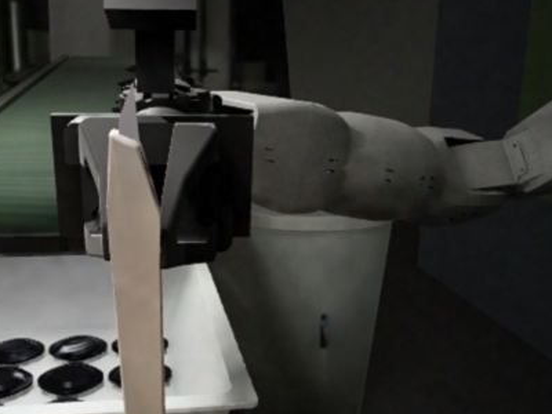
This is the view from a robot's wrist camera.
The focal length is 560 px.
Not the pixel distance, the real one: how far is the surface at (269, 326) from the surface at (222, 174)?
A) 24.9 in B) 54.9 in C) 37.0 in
B
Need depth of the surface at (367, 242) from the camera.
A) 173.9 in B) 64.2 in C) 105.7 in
B
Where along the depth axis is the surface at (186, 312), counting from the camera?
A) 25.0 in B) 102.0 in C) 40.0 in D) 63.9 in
A
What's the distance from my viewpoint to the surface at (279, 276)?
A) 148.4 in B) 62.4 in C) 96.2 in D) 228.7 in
B
